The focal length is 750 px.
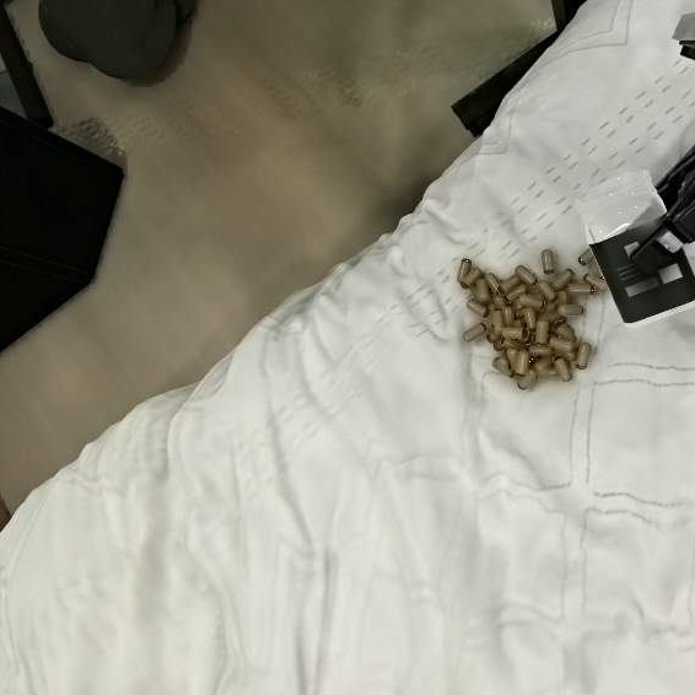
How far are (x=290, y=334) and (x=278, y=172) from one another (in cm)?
90.4

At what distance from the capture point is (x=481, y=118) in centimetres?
145.9

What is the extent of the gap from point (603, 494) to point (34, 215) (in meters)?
1.370

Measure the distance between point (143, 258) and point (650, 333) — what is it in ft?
4.415

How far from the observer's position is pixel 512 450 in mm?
732

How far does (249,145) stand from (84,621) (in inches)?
45.97

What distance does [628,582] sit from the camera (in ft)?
2.192

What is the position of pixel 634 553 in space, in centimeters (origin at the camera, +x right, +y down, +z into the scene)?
(25.6, 18.1, 66.5)

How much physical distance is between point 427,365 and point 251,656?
336mm

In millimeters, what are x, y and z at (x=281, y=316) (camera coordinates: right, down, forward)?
(-75, -40, 895)

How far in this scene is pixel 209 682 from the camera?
0.818 m

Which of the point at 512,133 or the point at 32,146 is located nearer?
the point at 512,133

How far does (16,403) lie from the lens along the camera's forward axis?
1.859m

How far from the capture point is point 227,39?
1765 millimetres

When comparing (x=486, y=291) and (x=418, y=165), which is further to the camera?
(x=418, y=165)

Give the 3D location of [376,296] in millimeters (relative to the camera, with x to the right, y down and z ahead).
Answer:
(33, -57, 801)

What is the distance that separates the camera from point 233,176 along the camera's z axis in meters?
1.714

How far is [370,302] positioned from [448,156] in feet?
2.708

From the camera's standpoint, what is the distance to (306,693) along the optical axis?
77.5 centimetres

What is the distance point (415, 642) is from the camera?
2.451 feet
